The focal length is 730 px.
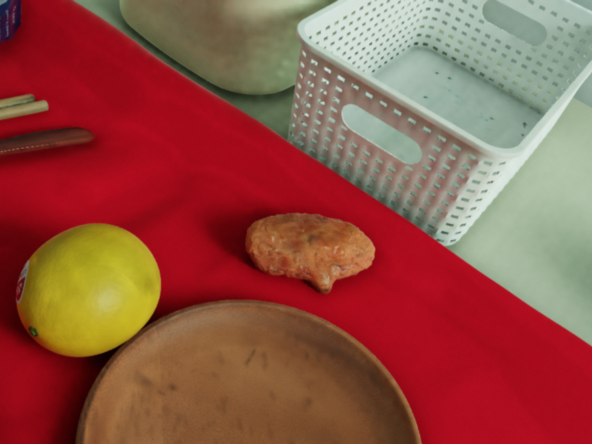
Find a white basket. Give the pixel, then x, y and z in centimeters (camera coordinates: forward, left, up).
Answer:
[404, 157], at (49.5, -7.4, 4.4)

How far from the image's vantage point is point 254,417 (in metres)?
0.332

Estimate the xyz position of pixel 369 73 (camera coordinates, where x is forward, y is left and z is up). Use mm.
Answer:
(549, -56, 112)

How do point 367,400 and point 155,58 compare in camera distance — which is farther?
point 155,58

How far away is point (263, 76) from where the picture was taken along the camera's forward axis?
495 mm

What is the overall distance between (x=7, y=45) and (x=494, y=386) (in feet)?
1.211

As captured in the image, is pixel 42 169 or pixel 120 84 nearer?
pixel 42 169

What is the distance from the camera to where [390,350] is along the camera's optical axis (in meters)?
0.380

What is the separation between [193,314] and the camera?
35.4 cm

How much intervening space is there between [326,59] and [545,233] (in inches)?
7.53

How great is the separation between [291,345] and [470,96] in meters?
0.293

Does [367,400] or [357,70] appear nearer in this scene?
[367,400]

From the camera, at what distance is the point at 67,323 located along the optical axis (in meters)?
0.308

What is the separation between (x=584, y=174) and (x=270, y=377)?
310mm

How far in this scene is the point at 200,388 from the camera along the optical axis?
337 mm

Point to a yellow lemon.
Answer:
(72,307)

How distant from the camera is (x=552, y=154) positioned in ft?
1.776

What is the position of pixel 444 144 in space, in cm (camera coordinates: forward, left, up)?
(39.4, -8.1, 4.2)

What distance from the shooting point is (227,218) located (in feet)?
1.380
